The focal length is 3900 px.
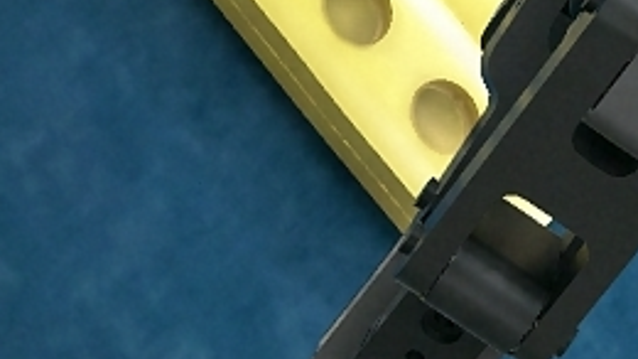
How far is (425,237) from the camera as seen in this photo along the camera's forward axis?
1.743 ft

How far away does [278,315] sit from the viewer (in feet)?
2.924

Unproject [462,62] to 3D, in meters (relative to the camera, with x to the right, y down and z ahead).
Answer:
(0.033, -0.027, 0.907)

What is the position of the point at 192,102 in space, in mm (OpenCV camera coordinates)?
(-29, -18, 893)

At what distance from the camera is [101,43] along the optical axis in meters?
0.886

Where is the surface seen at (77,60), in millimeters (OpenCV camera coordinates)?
(-54, -27, 882)

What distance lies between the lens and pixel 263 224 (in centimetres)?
89.5

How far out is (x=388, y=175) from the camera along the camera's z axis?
89.5 cm

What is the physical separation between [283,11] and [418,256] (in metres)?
0.360

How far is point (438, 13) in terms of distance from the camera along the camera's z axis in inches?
35.72

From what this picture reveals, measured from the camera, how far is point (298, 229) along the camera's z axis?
2.948 ft

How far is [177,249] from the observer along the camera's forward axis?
0.883 m

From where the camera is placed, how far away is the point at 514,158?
20.53 inches
